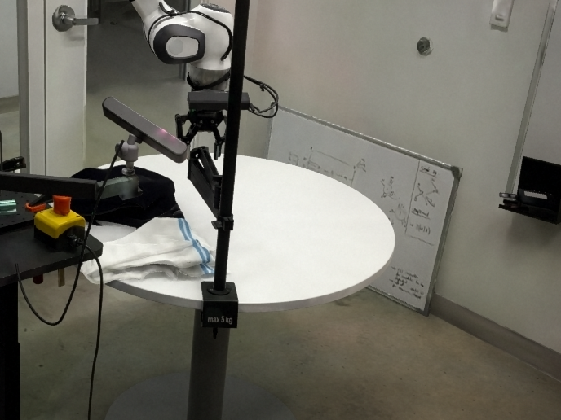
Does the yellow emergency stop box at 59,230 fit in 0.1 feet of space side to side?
no
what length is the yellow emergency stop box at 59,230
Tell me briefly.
Approximately 0.3 feet.
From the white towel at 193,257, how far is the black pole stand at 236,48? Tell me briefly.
About 1.7 feet apart.
